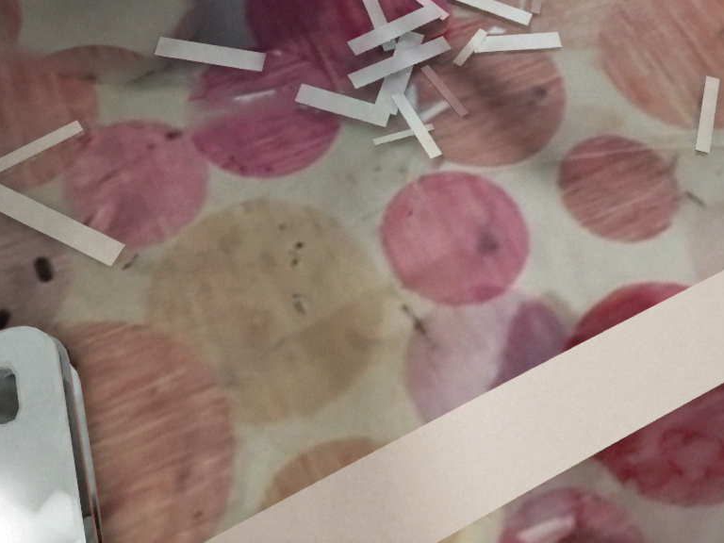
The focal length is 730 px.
Q1. Nearer to camera: the thin rounded slab @ <63, 357>, or the small paper snippet @ <202, 53>?
A1. Looks like the thin rounded slab.

Q2. Nearer to camera: the point at <42, 486>, or the point at <653, 359>?
A2. Looks like the point at <42, 486>.

Q3. What's the distance to the long paper strip @ <418, 487> from the camera position? Roughly is fine.
A3. About 19 centimeters.

Q4. If you measured straight from the long paper strip @ <418, 487> to the small paper snippet @ <202, 53> with a ruler, what would you get? Roughly is fine.
A4. Looks like 15 centimeters.

Q5. Check: the point at <554, 362> nearer than 50 centimeters to camera?
A5. Yep.

Q6. I want to know how far the point at <487, 432> is from the camera. Roughly is fine.
A6. Around 19 centimeters.

Q7. Depth of the point at <507, 400> from the viewer? Roughly is fine.
A7. That's 20 centimeters.

